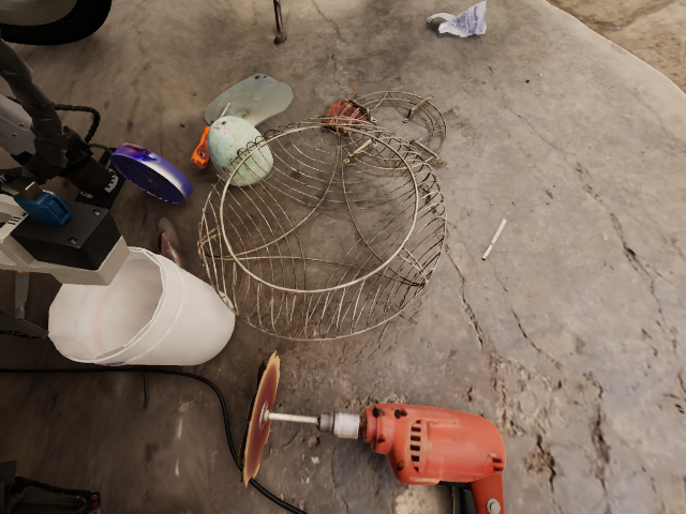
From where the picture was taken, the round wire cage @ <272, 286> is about 30.9 cm away.
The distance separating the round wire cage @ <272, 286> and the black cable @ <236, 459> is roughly 24.0 cm.
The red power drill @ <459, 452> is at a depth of 28.4 cm.
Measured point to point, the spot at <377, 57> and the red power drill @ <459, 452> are 84.6 cm apart.
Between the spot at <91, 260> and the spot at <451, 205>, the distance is 49.7 cm.
